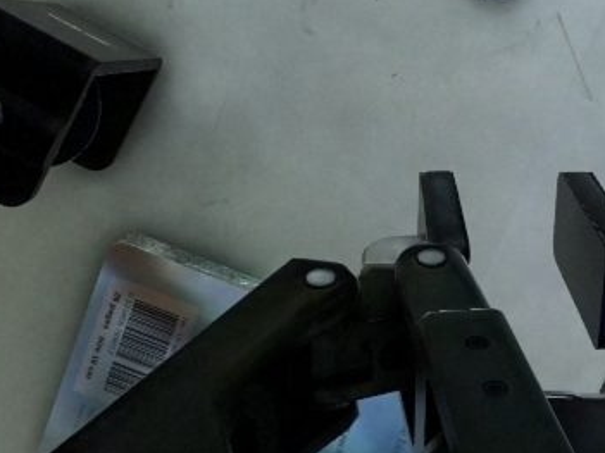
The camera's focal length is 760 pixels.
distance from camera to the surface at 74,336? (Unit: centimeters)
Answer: 33.4
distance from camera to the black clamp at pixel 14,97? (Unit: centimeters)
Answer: 23.7
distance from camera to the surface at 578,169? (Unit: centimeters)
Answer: 28.9
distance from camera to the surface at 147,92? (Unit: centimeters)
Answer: 30.0
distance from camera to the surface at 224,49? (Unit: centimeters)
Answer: 29.6
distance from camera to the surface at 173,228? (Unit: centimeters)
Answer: 31.7
